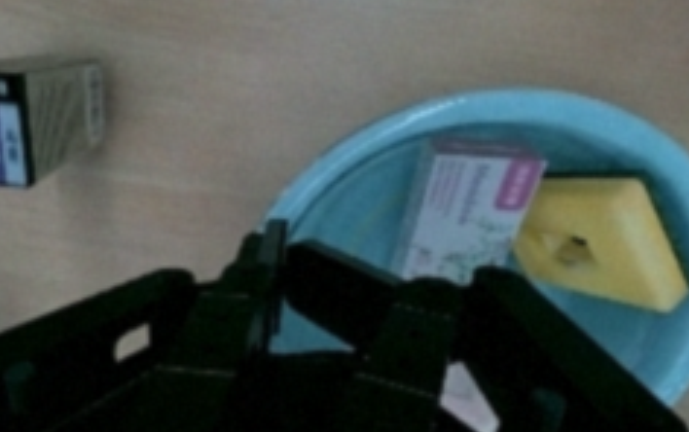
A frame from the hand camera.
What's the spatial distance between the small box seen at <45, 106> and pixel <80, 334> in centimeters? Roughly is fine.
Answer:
16 centimeters
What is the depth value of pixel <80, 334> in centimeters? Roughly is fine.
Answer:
8 centimeters
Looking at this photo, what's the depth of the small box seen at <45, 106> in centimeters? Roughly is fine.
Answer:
20 centimeters
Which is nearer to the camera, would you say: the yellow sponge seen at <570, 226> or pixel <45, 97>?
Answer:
pixel <45, 97>
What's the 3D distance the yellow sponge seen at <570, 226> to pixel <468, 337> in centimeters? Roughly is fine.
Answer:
15 centimeters
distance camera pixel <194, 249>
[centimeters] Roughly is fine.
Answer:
30 centimeters
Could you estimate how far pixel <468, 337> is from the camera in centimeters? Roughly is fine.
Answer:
12 centimeters
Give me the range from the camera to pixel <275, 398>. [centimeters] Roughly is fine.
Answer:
7 centimeters
